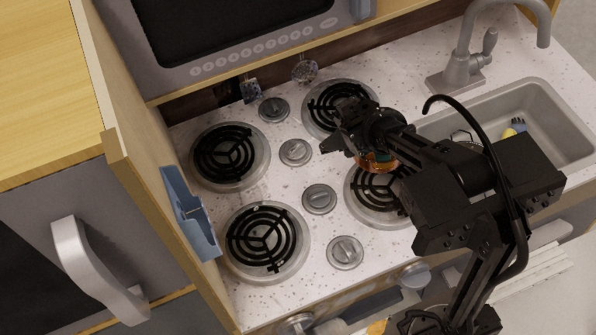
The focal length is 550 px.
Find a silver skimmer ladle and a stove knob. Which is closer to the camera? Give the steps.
Silver skimmer ladle: pixel (298, 65), depth ~ 87.4 cm
Stove knob: pixel (340, 250), depth ~ 78.9 cm
Comparison: 78.9 < 87.4
Answer: stove knob
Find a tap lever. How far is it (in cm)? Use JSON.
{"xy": [489, 45], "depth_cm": 88.0}
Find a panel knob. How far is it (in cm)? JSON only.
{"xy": [416, 277], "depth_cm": 83.0}
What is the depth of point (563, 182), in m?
0.382
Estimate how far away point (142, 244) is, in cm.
50.1
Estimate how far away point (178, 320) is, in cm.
67.0
